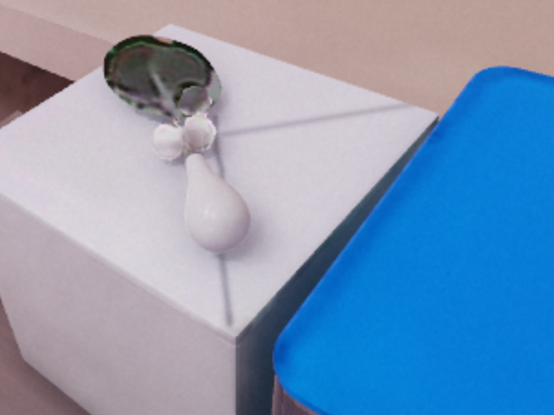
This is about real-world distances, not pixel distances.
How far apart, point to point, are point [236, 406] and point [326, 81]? 4.1 in
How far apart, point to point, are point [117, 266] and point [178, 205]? 0.9 in
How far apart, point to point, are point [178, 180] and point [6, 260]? 2.5 in
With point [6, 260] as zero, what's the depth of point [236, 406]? -1.4 in
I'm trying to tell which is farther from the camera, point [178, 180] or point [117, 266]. point [178, 180]
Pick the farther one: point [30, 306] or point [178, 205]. point [30, 306]
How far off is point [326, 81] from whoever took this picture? 8.1 in
